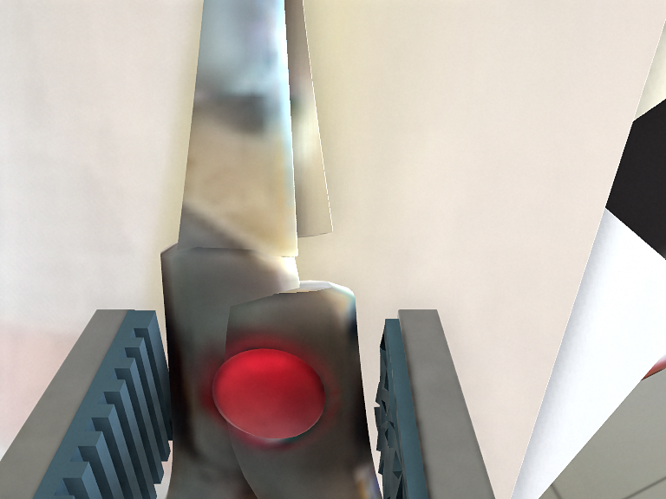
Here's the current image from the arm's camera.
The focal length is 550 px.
the scissors @ <227, 375> camera distance: 80 millimeters
proximity winner point <483, 216> vs point <205, 421>: point <205, 421>
point <491, 346> depth value: 144 millimeters
